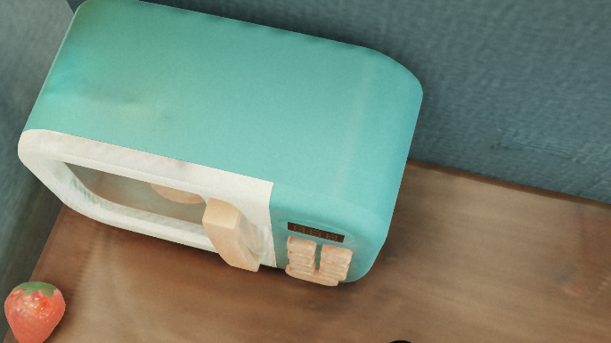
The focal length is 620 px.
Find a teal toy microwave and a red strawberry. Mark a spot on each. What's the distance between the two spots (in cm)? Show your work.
Teal toy microwave: at (191, 147), depth ≈ 33.0 cm
Red strawberry: at (31, 311), depth ≈ 41.9 cm
Offset in the image plane ≈ 15.7 cm
Depth offset = 41.9 − 33.0 = 8.9 cm
Straight-line distance = √(offset in the image plane² + depth offset²) = √(15.7² + 8.9²) = 18.0 cm
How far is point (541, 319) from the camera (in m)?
0.436
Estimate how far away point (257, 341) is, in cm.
44.1
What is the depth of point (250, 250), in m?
0.427
